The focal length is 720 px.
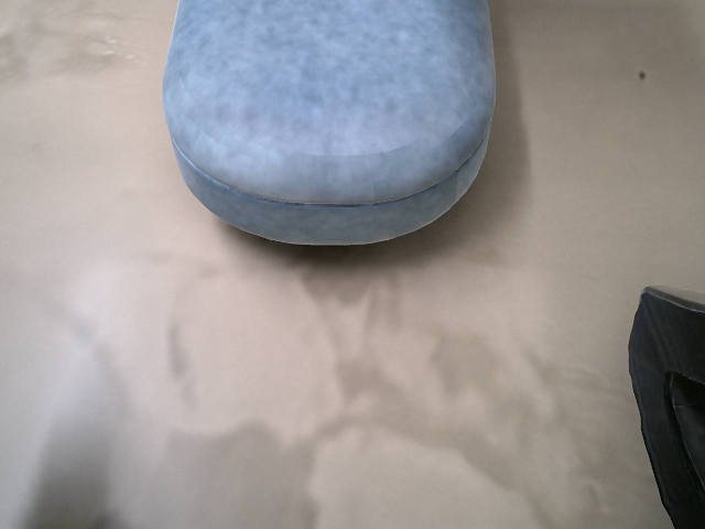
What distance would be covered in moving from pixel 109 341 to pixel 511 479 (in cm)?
7.3

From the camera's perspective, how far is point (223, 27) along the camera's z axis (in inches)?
4.89

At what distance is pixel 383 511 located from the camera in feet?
0.37

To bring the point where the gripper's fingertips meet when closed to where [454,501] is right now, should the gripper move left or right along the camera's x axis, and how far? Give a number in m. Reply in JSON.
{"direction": "right", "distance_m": 0.024}

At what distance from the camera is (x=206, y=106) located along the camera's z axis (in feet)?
0.39

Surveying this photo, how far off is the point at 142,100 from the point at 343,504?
0.10 m

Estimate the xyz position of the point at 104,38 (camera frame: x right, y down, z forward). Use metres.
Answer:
(-0.061, -0.056, 0.178)

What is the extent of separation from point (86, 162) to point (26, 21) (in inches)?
2.16

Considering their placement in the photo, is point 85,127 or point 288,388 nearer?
point 288,388

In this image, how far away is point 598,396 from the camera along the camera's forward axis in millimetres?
123

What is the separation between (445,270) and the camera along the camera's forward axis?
0.451 ft

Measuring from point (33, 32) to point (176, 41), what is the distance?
7.4 cm

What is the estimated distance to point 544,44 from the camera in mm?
176

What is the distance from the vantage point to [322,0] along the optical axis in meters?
0.13

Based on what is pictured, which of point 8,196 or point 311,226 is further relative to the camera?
point 8,196

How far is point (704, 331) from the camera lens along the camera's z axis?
0.08 metres

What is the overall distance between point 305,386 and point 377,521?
0.03 meters

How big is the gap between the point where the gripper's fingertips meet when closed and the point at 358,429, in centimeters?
2.9

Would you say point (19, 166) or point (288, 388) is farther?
point (19, 166)

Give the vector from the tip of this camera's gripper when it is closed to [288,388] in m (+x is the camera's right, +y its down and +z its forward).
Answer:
(-0.003, 0.012, 0.026)

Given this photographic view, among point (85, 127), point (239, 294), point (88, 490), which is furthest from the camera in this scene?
point (85, 127)

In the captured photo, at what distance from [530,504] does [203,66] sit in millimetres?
88

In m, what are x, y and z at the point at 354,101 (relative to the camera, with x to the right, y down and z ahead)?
(0.000, -0.026, 0.118)

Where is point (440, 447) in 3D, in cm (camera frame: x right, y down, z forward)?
(1.4, 3.0, 11.8)

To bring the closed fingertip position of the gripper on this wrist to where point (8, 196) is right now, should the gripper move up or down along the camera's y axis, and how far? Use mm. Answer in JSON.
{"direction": "up", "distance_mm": 24}

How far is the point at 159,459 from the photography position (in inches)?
4.59

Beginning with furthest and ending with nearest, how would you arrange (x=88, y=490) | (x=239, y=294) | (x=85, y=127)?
(x=85, y=127)
(x=239, y=294)
(x=88, y=490)
